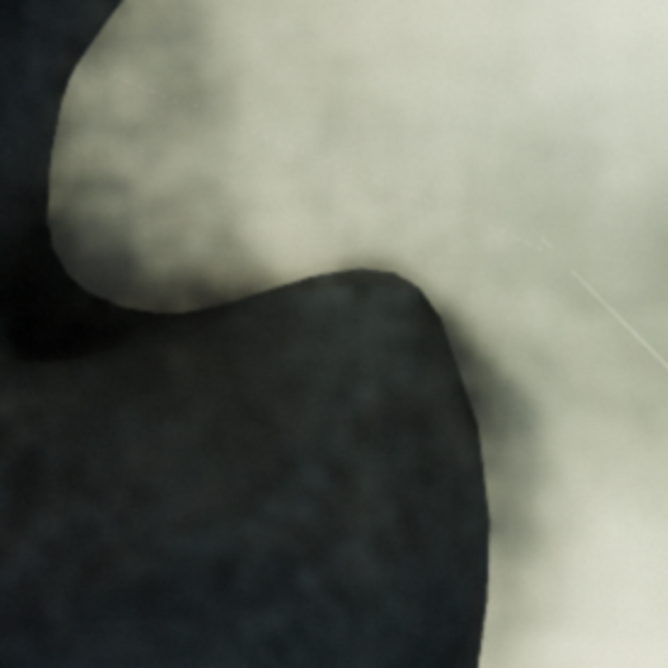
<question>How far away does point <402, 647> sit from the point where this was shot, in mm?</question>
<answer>142 mm</answer>
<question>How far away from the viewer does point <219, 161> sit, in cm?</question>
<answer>16.2 cm</answer>
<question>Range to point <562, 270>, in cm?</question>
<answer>16.1 cm</answer>
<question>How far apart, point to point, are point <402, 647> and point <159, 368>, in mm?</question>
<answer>32 mm</answer>
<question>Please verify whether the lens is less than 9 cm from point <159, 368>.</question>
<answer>Nope</answer>
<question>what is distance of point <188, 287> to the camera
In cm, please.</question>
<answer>16.9 cm</answer>
